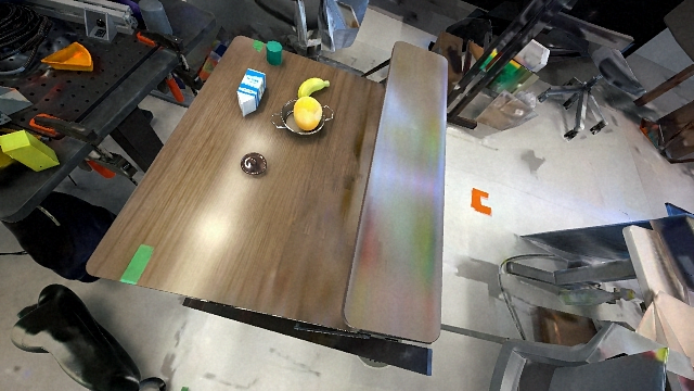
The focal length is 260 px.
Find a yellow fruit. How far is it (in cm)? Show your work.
Location: (310, 105)
Edge pixels: (294, 113), (322, 113)
Size in pixels = 322 - 294 = 28 px
Physical size ≈ 6.1 cm
Depth = focal length · physical size / size in pixels = 260 · 6.1 / 28 = 56.6 cm
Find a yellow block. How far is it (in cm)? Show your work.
Location: (10, 146)
Edge pixels: (22, 162), (36, 138)
Size in pixels = √((36 - 22)² + (162 - 138)²) = 28 px
Physical size ≈ 4.2 cm
Depth = focal length · physical size / size in pixels = 260 · 4.2 / 28 = 39.0 cm
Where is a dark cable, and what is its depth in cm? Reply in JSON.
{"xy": [33, 42], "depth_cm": 45.2}
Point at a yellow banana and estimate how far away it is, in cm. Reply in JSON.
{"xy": [311, 84], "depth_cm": 62.7}
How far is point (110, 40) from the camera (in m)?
0.534
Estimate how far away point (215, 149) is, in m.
0.529
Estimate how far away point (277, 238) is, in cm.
48.2
